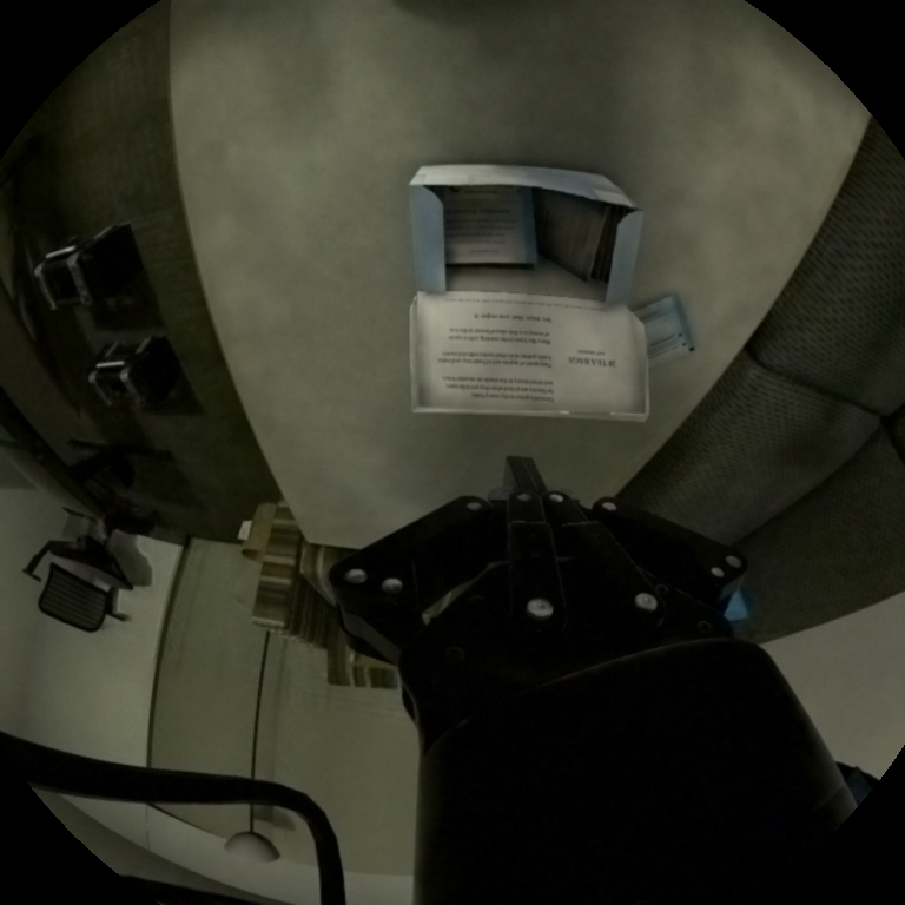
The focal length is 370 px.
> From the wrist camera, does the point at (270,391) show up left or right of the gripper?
left
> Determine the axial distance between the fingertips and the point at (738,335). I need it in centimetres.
16.3
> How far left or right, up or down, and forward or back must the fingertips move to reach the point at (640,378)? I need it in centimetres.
7.9 right, then 4.1 up, then 4.0 forward
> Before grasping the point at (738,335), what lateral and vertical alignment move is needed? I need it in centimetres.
27.1 right, then 7.6 up
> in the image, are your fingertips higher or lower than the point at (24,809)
higher
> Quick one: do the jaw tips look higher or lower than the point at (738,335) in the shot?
lower
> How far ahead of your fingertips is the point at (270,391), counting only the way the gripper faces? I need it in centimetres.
23.1
